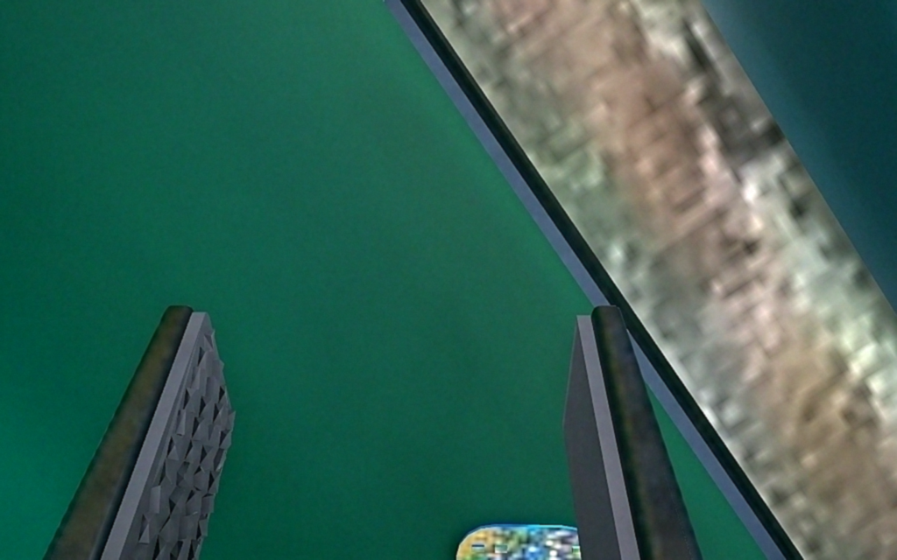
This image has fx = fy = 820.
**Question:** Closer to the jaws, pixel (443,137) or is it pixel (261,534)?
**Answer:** Pixel (443,137)

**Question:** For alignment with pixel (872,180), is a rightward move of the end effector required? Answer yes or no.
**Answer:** Yes

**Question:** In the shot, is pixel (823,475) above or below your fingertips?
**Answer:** Below

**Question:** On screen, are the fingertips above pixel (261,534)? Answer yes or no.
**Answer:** Yes

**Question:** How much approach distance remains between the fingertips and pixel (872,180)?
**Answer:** 7.3 cm

